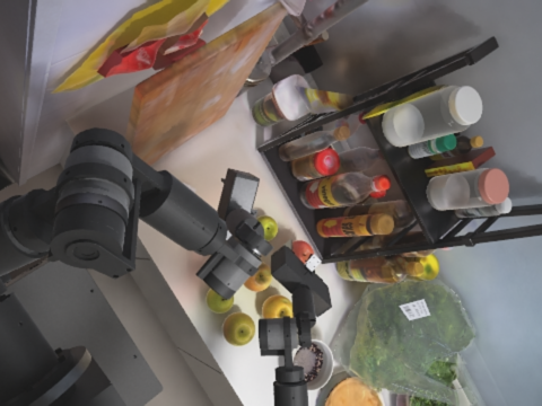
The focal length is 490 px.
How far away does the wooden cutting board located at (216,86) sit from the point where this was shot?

93.9 centimetres

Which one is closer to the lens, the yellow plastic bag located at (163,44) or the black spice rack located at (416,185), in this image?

The yellow plastic bag

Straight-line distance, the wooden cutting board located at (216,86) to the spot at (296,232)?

51.1 centimetres

